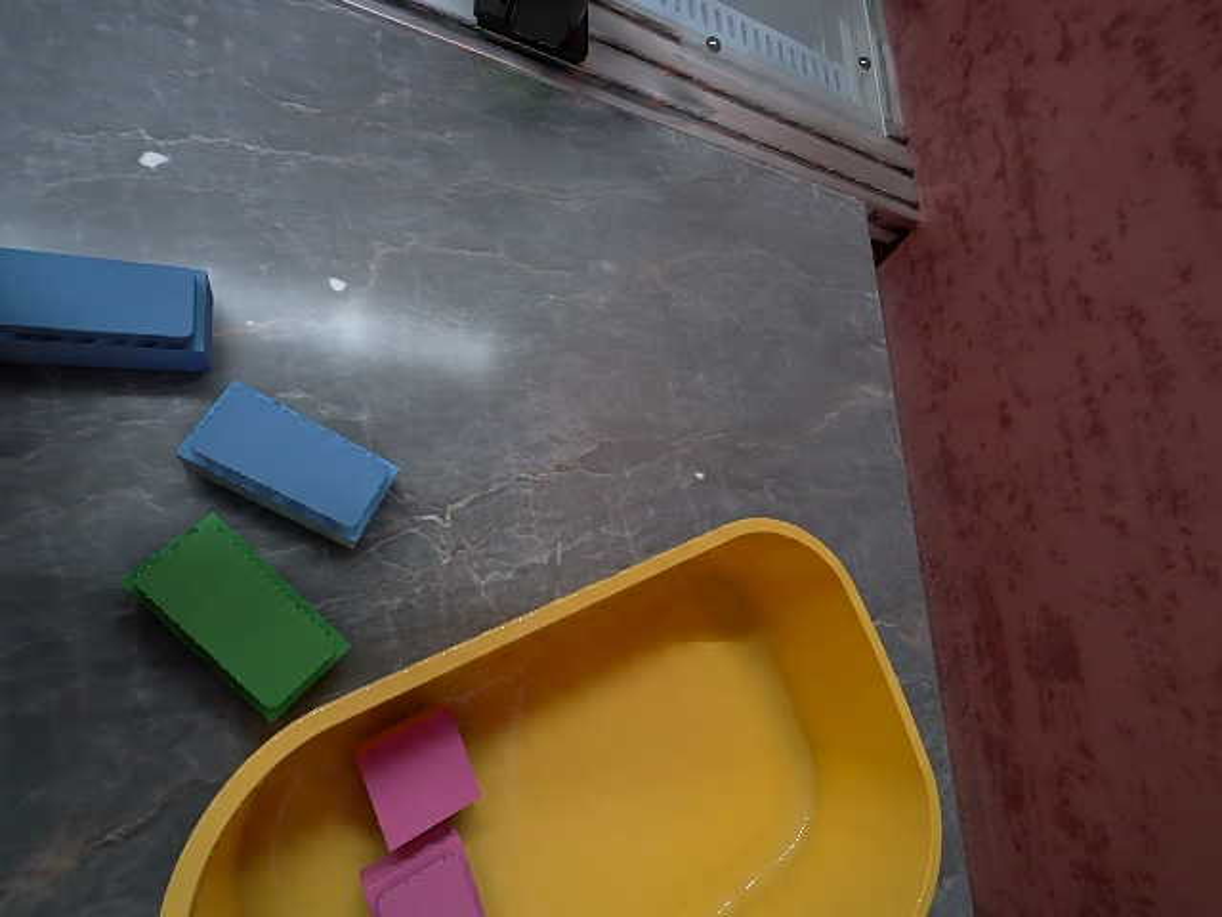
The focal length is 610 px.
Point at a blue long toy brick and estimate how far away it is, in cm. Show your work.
Pixel: (86, 291)
Opposite edges: (103, 366), (108, 259)
Span in the image = sqrt((108 - 103)^2 + (366 - 259)^2) = 107 px
Real span ≈ 3.6 cm
Distance from the camera = focal length * real span / span in the image = 610 * 3.6 / 107 = 20.5 cm
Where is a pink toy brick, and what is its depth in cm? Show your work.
Pixel: (442, 778)
Opposite edges: (392, 726), (440, 821)
Span in the image = sqrt((440 - 392)^2 + (821 - 726)^2) = 106 px
Real span ≈ 3.5 cm
Distance from the camera = focal length * real span / span in the image = 610 * 3.5 / 106 = 20.1 cm
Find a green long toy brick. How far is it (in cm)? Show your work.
Pixel: (197, 589)
Opposite edges: (165, 546), (309, 685)
Span in the image = sqrt((309 - 165)^2 + (685 - 546)^2) = 200 px
Real span ≈ 6.2 cm
Distance from the camera = focal length * real span / span in the image = 610 * 6.2 / 200 = 18.9 cm
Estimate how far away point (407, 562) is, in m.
0.24
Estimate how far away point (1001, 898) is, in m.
0.36
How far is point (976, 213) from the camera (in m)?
0.42
